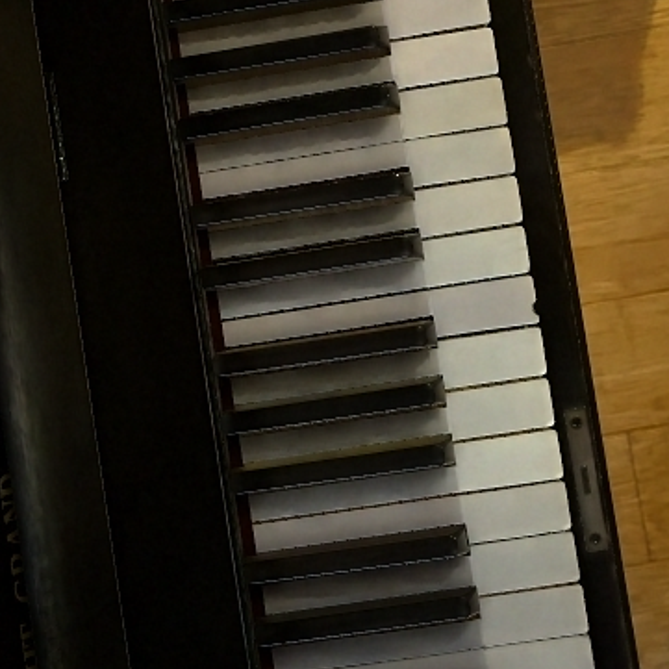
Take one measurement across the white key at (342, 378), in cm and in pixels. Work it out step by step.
True span ~ 14.5 cm
Opposite edges: (231, 394), (542, 350)
Apparent span = sqrt((542 - 231)**2 + (394 - 350)**2) = 314 px
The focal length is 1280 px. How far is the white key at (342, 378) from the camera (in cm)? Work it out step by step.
Distance = focal length * true span / apparent span = 1280 * 14.5 / 314 = 59.1 cm
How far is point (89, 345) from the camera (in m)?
0.49
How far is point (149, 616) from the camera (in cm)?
49.1
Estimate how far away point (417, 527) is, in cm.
59.1
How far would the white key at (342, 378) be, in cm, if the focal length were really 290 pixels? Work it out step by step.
Distance = focal length * true span / apparent span = 290 * 14.5 / 314 = 13.4 cm
